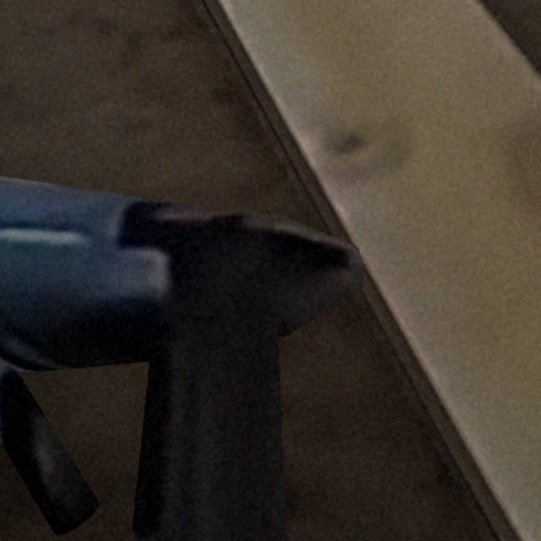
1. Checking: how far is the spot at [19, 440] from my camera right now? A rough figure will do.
6 inches
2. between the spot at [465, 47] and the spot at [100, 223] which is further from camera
The spot at [465, 47]
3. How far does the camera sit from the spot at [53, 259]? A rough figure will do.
6 inches
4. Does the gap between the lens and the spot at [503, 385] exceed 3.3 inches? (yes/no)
Yes
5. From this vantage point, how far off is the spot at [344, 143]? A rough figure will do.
9 inches
